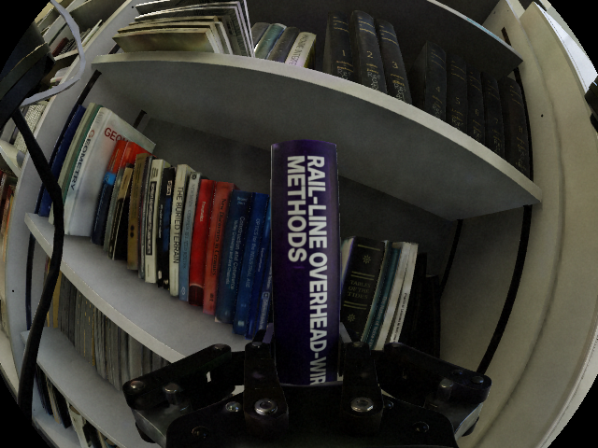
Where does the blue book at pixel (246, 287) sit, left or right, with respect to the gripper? Left, I think.
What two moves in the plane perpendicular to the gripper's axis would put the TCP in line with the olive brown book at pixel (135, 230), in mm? Go 322 mm to the left and 86 mm up.
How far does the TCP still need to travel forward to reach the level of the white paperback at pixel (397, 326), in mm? 208 mm in the pointing direction.
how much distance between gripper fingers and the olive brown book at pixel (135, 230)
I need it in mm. 397 mm from the fingertips.
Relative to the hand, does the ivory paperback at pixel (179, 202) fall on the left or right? I'm going with left.
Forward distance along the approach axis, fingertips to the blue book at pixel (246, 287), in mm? Around 195 mm forward.
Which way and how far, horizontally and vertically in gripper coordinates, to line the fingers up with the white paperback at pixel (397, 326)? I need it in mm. To center the white paperback at pixel (397, 326) on the tool axis, the gripper moves 165 mm to the right and 80 mm down.
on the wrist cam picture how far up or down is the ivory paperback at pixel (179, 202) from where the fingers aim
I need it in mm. Offset is 137 mm up.
